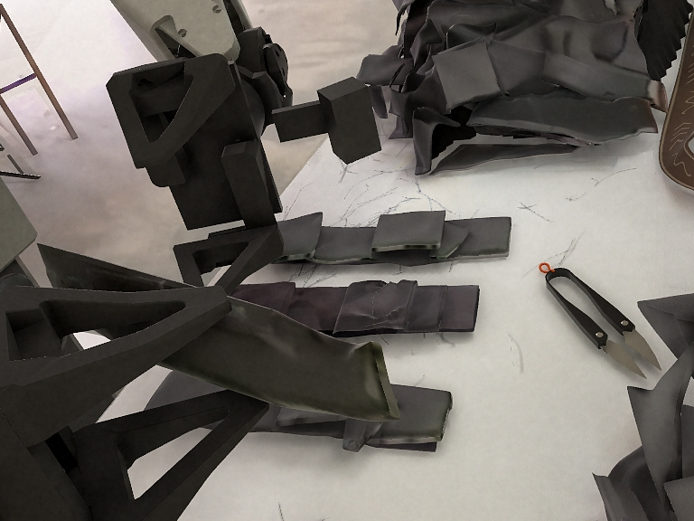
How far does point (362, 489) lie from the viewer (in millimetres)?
417

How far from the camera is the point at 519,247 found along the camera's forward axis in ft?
1.77

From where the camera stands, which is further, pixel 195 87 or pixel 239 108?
pixel 239 108

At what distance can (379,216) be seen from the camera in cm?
59.1

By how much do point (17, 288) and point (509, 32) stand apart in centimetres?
51.4

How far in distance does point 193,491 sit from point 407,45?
1.819 feet

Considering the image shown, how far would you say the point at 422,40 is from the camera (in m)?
0.67

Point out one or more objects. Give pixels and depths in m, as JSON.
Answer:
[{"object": "black bag", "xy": [679, 117], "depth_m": 0.597}, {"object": "black thread snips", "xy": [602, 304], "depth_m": 0.465}]

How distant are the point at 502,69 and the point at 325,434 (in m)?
0.37

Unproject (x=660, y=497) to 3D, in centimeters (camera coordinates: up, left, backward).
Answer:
(-10.2, -13.4, -31.2)

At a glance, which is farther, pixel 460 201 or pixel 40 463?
pixel 460 201

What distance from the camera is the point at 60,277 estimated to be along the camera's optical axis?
335 millimetres

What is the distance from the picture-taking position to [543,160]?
24.29 inches

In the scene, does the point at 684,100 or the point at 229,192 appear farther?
the point at 684,100

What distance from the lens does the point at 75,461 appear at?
280 millimetres

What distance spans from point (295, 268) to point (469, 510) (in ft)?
0.86

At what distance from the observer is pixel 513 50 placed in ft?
2.10

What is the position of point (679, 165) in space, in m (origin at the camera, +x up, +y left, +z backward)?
(0.070, -0.245, -0.536)
